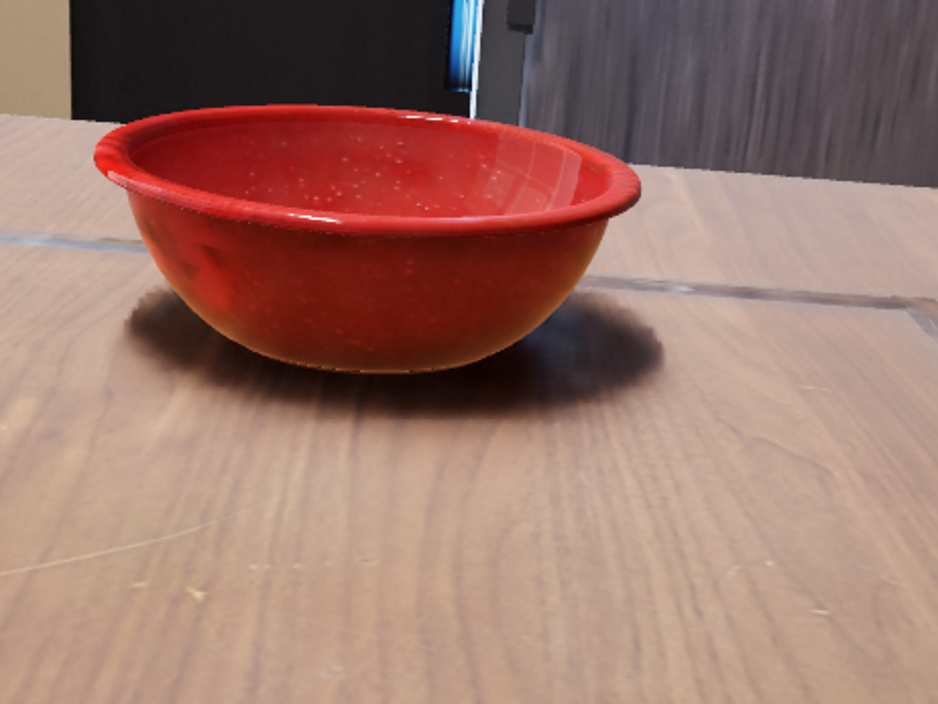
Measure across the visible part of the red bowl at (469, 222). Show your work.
True size ≈ 12.9 cm
Edge pixels: (142, 240), (602, 240)
Apparent size = 602 - 142 = 460 px
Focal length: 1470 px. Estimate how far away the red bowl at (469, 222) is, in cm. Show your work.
Depth = focal length × true size / apparent size = 1470 × 12.9 / 460 = 41.2 cm
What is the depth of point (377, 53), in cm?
185.2
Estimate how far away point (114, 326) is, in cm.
44.2
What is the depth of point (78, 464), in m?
0.347
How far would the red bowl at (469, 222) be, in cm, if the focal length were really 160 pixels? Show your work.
Depth = focal length × true size / apparent size = 160 × 12.9 / 460 = 4.5 cm
